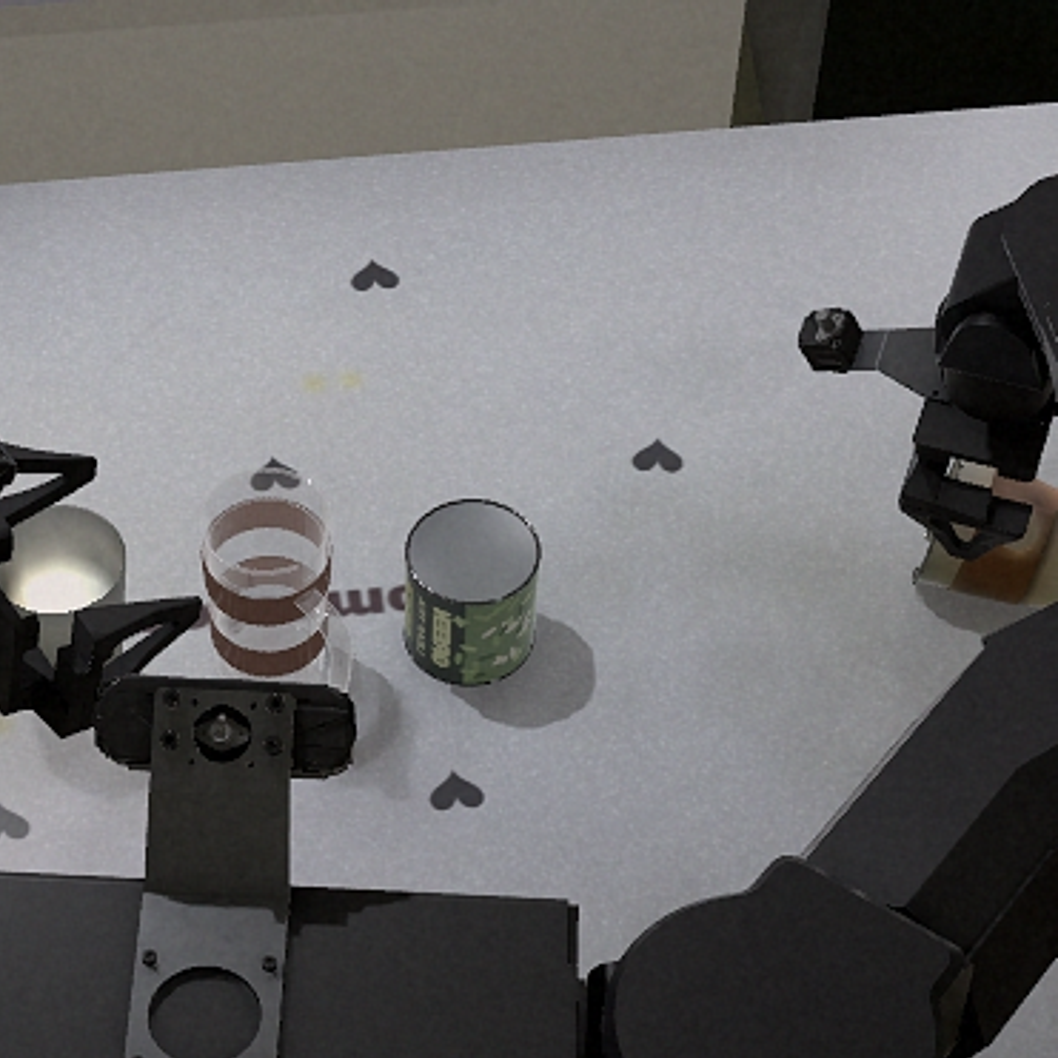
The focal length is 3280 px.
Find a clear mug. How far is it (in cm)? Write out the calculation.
Pixel: (243, 546)
Endpoints: (208, 591), (330, 576)
Span in the image = √((330 - 208)² + (591 - 576)²) = 123 px
Real span ≈ 6.6 cm
Distance = focal length × real span / span in the image = 3280 × 6.6 / 123 = 176.0 cm
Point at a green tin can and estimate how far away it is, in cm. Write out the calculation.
Pixel: (452, 623)
Endpoints: (468, 686), (475, 499)
Span in the image = √((475 - 468)² + (686 - 499)²) = 187 px
Real span ≈ 10.5 cm
Distance = focal length × real span / span in the image = 3280 × 10.5 / 187 = 184.2 cm
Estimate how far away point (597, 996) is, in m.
1.18
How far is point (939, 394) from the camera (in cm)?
171.8
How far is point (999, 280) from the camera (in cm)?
160.6
